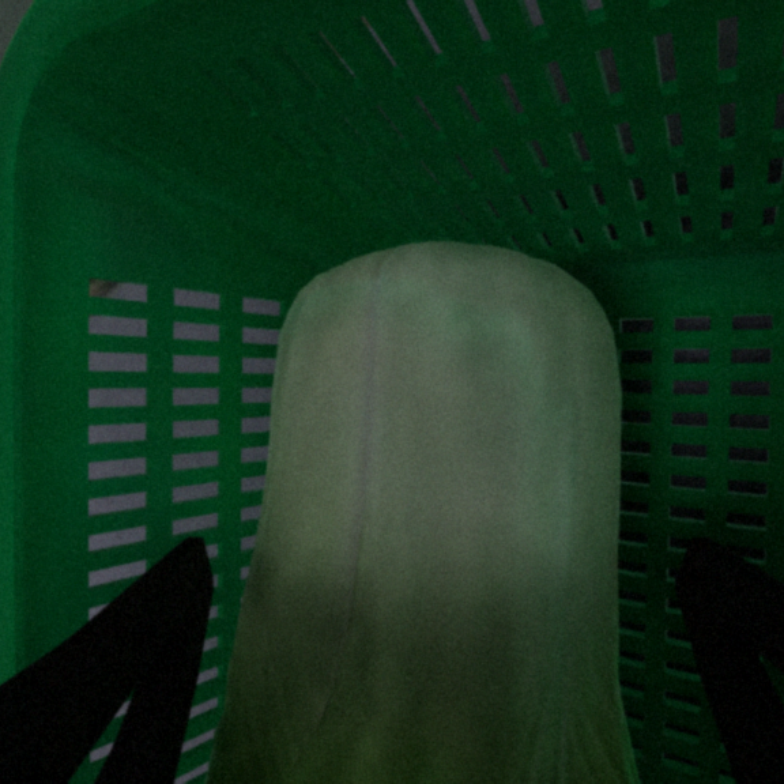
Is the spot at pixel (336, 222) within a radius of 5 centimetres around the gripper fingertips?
No.
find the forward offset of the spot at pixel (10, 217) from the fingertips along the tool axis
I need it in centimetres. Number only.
2.2
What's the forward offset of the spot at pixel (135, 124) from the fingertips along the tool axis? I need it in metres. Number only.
0.038
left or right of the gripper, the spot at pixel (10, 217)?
left
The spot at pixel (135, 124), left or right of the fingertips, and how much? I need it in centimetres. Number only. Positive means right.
-5.7
